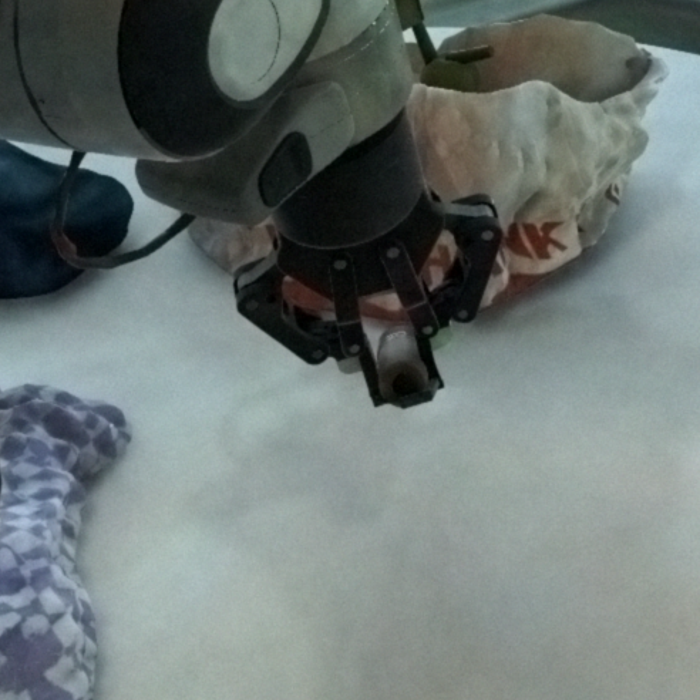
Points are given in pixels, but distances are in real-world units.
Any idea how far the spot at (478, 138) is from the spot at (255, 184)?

Close to 38.1 centimetres.

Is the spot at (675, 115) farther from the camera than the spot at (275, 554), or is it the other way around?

My answer is the spot at (675, 115).

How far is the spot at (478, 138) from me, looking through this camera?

I'd estimate 100.6 centimetres.

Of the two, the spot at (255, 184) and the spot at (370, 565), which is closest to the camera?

The nearer one is the spot at (255, 184).

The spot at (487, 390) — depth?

About 96.1 centimetres.

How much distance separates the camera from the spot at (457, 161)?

Depth: 101.2 centimetres.

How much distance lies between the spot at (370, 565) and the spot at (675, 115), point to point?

53.3 centimetres or so.

